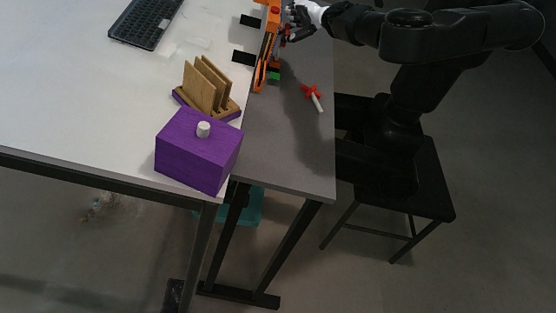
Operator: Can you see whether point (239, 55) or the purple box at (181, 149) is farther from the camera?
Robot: point (239, 55)
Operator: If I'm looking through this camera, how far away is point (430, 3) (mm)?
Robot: 1027mm
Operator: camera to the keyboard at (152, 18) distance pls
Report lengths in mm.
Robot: 1078mm
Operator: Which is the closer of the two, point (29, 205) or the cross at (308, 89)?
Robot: the cross at (308, 89)
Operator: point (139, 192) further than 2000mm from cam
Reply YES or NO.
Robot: NO
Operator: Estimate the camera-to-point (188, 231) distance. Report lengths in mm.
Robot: 1517mm
